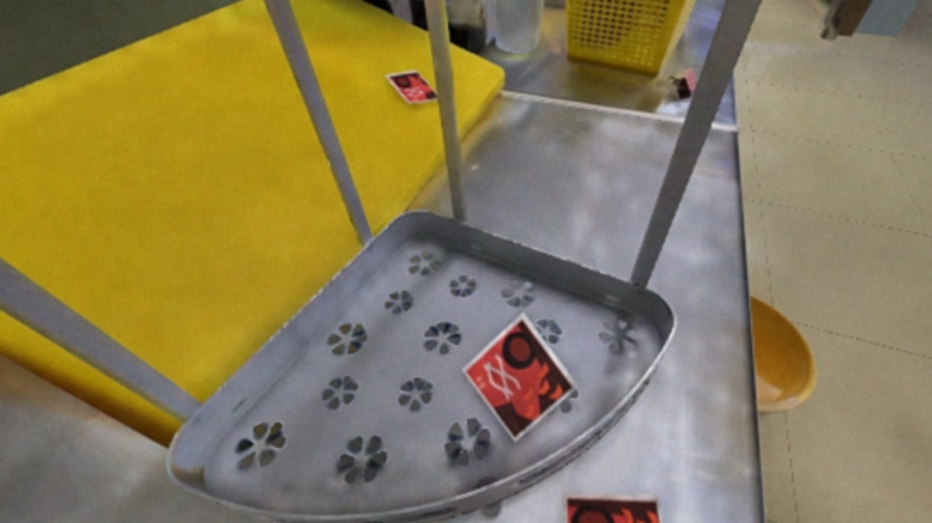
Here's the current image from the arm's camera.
Operator: Width of the red packet near (510, 378) please.
(a) 2.8 cm (b) 5.6 cm
Robot: b
Operator: Measure the straight-line distance from the yellow basket near (652, 0) to the red packet near (510, 378).
(a) 96.7 cm (b) 58.4 cm
Robot: b
Operator: What's the depth to the red packet near (510, 378)?
(a) 26.0 cm (b) 54.6 cm (c) 114.6 cm (d) 12.4 cm
Robot: a
